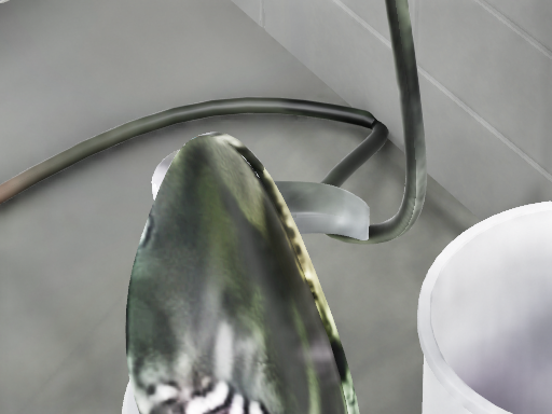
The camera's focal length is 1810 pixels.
less depth (the dark green utensil near <226, 253> vs the dark grey cable near <349, 167>): dark green utensil
less depth (the point at <547, 395> vs the point at <325, 59>): point at <547, 395>
less depth (the point at <68, 3> vs the point at <3, 350>): point at <3, 350>
the point at <96, 135> depth (from camera) (millimeters): 674
the point at <80, 77> depth estimate (millimeters): 710
the point at <180, 65> observed depth (millimeters): 714
